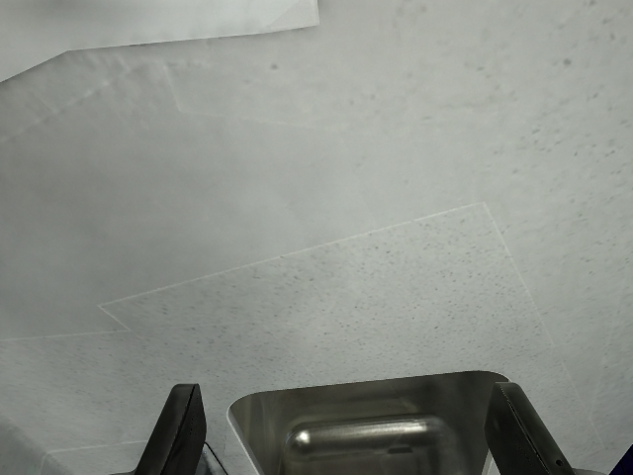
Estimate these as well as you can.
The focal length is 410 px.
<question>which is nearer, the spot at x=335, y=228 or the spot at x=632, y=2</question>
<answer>the spot at x=632, y=2</answer>
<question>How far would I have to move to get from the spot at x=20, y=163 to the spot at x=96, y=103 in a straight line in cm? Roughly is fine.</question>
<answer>6 centimeters</answer>
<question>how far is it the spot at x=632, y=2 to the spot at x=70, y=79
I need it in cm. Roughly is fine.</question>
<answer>25 centimeters</answer>
